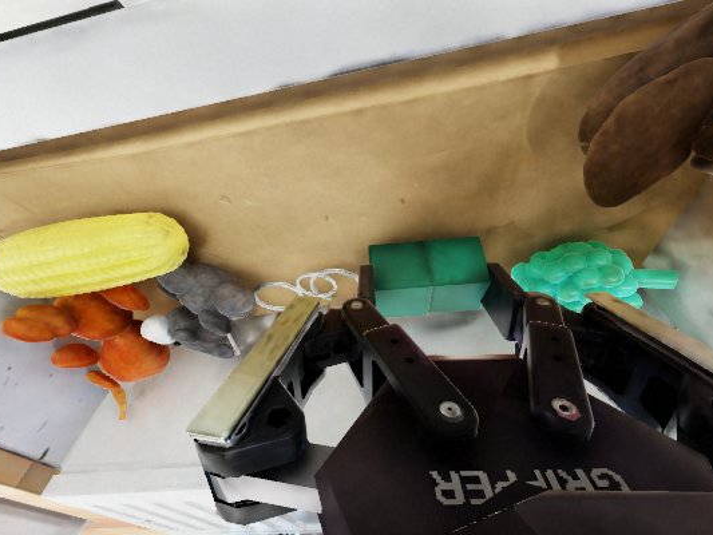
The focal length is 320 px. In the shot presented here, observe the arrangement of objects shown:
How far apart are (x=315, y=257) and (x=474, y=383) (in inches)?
4.46

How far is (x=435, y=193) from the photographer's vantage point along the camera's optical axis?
145 mm

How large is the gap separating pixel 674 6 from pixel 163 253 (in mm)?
202

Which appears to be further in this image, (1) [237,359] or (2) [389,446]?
(1) [237,359]

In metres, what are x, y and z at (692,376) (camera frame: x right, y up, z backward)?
(0.088, -0.028, -0.080)

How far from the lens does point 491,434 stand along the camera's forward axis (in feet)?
0.234

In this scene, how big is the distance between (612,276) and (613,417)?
0.098 m

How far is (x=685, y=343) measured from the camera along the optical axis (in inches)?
3.42

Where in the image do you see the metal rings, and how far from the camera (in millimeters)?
(339,270), 185 millimeters

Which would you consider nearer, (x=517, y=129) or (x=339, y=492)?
(x=339, y=492)

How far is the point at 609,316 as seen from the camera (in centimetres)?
10.5

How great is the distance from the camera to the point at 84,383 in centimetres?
19.7

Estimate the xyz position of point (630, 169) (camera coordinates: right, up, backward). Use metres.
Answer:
(0.077, 0.028, -0.086)

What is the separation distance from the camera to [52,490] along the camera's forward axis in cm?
17.0

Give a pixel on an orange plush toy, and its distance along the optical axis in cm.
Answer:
(129, 363), 17.5 cm

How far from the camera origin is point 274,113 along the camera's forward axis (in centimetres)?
12.0

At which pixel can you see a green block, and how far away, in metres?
[452,261], 0.159 metres

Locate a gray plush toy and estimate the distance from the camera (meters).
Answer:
(199, 281), 0.165 meters

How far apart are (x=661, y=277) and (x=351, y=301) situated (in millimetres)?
149

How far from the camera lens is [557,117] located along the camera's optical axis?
11.5 centimetres

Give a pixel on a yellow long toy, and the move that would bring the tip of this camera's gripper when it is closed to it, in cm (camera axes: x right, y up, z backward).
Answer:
[22, 258], offset (-17.6, 0.7, 2.9)

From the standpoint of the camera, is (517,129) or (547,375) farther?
(517,129)
